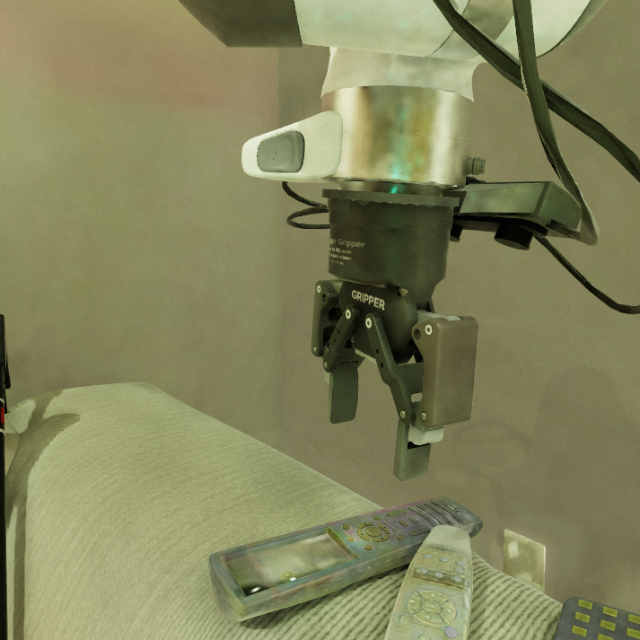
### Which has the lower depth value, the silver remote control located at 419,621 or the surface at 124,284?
silver remote control located at 419,621

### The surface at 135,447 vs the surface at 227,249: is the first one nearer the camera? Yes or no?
Yes

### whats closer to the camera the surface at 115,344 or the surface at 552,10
surface at 552,10

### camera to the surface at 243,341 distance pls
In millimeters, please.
1238

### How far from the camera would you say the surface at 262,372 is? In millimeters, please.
1284

